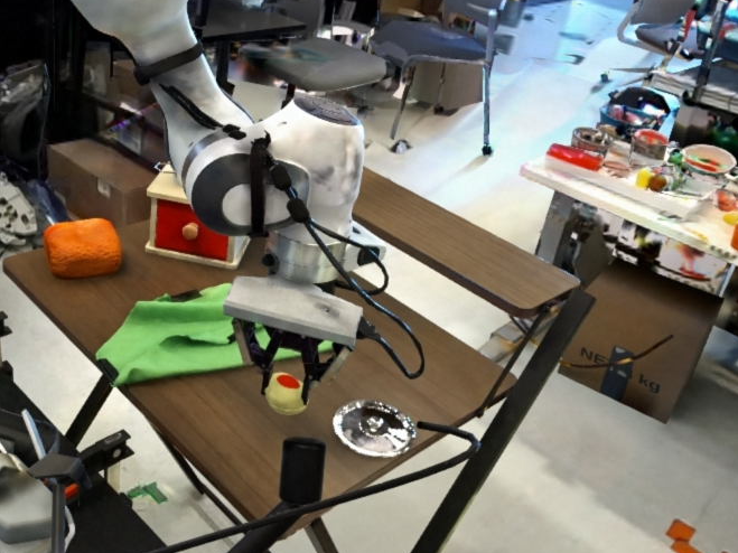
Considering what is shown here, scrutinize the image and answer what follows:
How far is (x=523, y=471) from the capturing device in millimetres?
2054

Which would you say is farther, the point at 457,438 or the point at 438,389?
the point at 457,438

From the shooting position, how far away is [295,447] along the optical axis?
47.6 centimetres

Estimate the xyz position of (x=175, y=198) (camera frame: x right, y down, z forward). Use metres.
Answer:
(-0.290, -0.116, 1.196)

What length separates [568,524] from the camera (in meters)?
1.930

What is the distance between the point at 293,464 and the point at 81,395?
1676 millimetres

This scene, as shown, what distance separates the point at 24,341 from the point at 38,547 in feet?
5.470

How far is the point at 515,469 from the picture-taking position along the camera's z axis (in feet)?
6.746

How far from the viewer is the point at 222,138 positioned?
2.477 ft

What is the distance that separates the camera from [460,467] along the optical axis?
6.652 ft

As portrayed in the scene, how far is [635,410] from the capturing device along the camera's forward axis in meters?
2.355

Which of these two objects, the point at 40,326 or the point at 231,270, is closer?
the point at 231,270

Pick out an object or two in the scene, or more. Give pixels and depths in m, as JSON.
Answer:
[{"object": "silver lid", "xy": [363, 419], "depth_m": 1.005}, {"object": "yellow plush", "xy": [290, 391], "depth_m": 0.937}]

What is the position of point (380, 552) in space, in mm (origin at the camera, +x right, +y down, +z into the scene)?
(20, 575, 1759)

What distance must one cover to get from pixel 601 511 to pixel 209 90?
61.14 inches

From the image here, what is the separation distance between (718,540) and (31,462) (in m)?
1.680

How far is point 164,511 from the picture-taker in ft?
5.717

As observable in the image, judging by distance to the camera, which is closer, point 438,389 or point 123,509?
point 123,509
